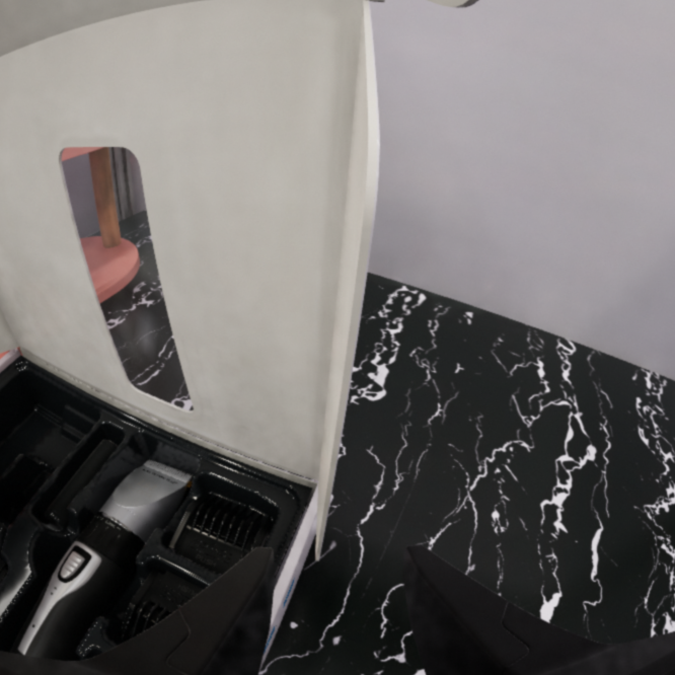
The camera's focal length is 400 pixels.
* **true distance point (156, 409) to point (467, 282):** 16.1 inches
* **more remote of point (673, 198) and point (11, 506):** point (673, 198)
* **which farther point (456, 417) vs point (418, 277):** point (418, 277)
